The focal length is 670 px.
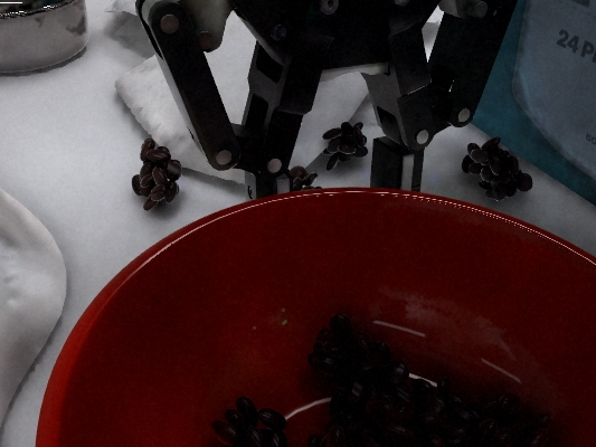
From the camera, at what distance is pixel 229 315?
0.214 meters

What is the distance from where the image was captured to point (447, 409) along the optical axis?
199mm

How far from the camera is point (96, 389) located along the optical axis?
165 millimetres

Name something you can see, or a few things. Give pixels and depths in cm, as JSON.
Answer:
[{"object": "low steel pot", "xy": [68, 24], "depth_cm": 40.7}]

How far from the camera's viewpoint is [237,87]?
1.098 ft

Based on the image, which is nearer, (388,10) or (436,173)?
(388,10)

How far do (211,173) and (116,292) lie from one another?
0.147 metres

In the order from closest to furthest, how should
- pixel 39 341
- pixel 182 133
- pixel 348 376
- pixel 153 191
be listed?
pixel 348 376 → pixel 39 341 → pixel 153 191 → pixel 182 133

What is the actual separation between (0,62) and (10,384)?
0.244m

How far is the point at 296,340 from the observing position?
225 mm

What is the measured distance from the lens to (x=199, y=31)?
207mm

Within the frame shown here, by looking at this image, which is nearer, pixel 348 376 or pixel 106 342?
pixel 106 342

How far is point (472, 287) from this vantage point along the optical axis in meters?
0.220

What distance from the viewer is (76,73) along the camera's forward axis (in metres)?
0.409

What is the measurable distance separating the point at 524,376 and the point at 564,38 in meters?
0.169

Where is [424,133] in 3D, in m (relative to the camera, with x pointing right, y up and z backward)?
(0.047, 0.034, -0.253)

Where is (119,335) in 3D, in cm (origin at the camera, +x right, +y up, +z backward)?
(-4.7, -3.0, -17.7)

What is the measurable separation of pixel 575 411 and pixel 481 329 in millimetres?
37
